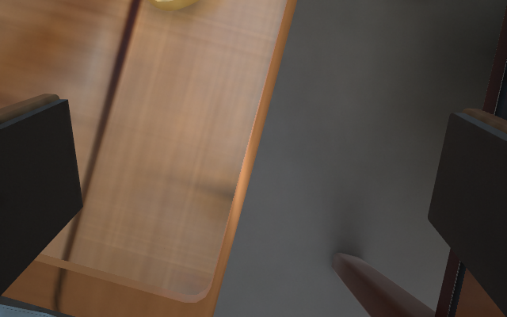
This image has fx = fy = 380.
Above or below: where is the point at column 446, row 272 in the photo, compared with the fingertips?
below
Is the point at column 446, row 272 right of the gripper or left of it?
right
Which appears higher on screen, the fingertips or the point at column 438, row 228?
the fingertips
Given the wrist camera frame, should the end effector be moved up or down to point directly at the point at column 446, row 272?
down
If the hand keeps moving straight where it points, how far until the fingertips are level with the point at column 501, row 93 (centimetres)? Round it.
about 29 centimetres
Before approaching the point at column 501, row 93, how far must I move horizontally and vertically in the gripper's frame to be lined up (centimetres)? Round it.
right by 24 centimetres / down by 4 centimetres
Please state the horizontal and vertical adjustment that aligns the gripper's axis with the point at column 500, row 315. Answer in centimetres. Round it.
right by 23 centimetres / down by 24 centimetres
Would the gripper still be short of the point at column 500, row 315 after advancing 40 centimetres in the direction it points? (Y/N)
N
